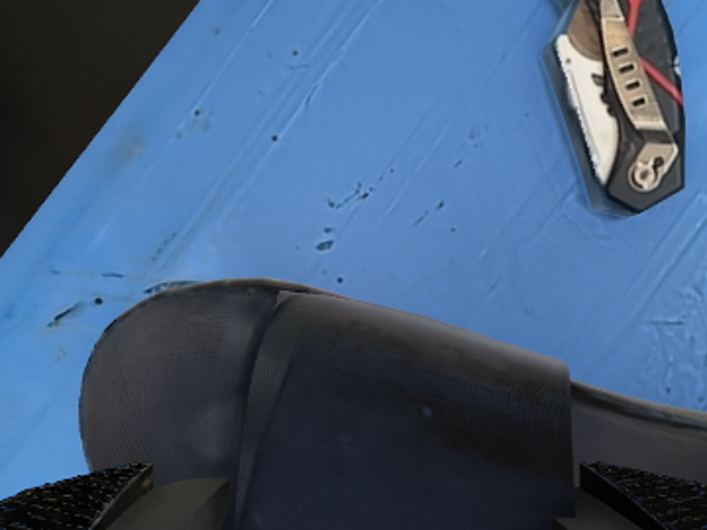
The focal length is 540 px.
The 3D distance between the point at column 627, row 40 and the point at column 226, row 436 comes to 8.1 inches.
Going straight from the point at column 144, row 313 to the point at column 599, row 105 covers 7.1 inches.
The point at column 110, row 491 is at a depth of 4.4 inches.
